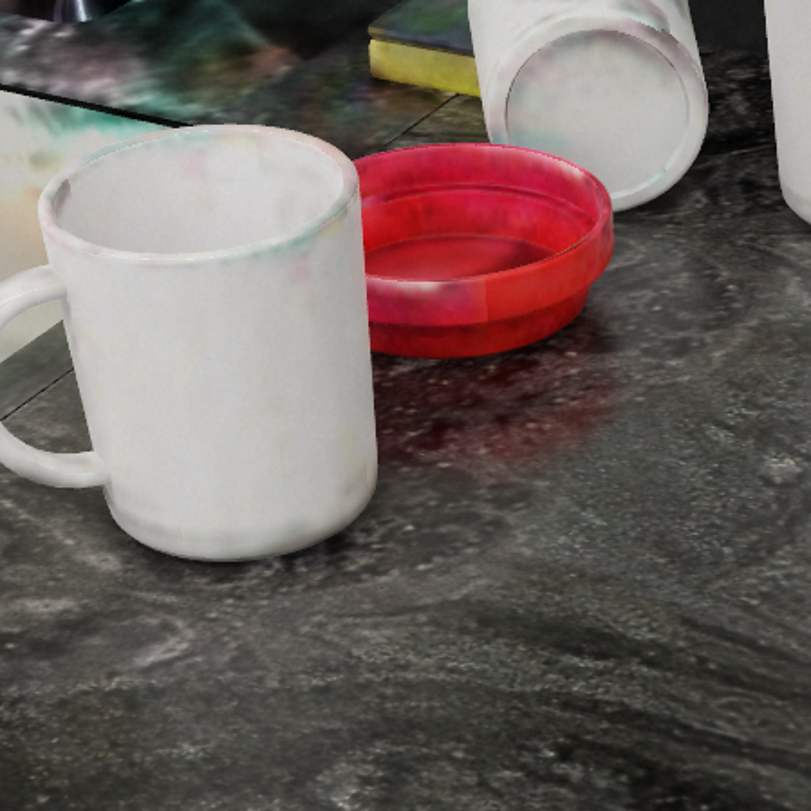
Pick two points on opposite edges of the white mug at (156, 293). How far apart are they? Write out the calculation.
Actual size ~ 11.0 cm
Endpoints: (146, 133), (174, 556)
Size in the image = sqrt((174 - 146)**2 + (556 - 133)**2) = 424 px
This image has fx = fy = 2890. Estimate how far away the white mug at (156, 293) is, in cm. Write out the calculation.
Distance = focal length * actual size / size in the image = 2890 * 11.0 / 424 = 75.0 cm
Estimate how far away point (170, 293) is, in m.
0.695
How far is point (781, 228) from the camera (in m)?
0.874
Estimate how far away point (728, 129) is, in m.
0.937
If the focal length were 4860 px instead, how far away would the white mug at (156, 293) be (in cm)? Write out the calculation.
Distance = focal length * actual size / size in the image = 4860 * 11.0 / 424 = 126.1 cm
